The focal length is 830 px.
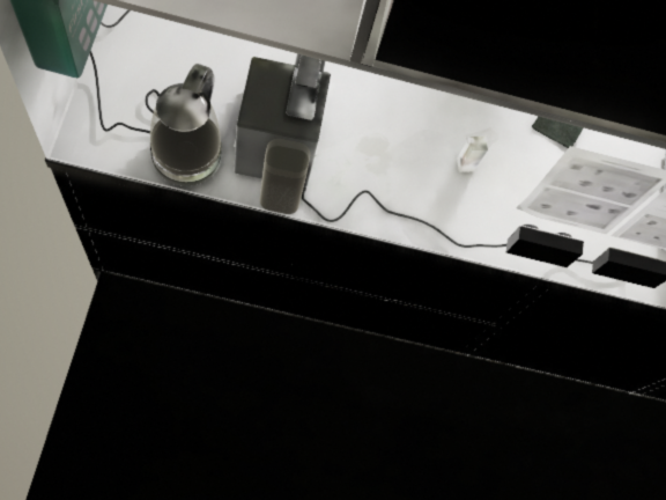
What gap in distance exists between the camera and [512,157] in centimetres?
210.0

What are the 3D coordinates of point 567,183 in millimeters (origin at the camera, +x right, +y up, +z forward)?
(442, 125, 1551)

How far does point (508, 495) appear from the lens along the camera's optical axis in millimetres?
2696

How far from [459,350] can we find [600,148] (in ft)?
2.76

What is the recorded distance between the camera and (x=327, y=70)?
2117 millimetres

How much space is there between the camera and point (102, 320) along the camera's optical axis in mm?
2725

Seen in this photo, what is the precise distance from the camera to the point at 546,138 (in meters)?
2.13

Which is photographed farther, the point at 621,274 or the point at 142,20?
the point at 142,20

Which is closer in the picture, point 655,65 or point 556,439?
point 655,65

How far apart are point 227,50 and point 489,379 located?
143.7 centimetres

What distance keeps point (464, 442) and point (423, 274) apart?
861 mm

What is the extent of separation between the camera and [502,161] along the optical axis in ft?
6.87

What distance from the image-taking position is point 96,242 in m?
2.41

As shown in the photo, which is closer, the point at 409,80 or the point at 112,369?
the point at 409,80

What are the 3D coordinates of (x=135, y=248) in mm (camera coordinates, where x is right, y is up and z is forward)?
(-560, 5, 2384)

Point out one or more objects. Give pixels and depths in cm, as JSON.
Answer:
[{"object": "clear whitish container", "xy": [476, 149], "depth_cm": 195.5}, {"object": "kettle", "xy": [179, 139], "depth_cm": 177.7}, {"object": "water tank", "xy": [282, 166], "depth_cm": 175.9}]

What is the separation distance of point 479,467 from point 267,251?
1094mm

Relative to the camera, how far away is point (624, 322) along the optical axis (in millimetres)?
2153
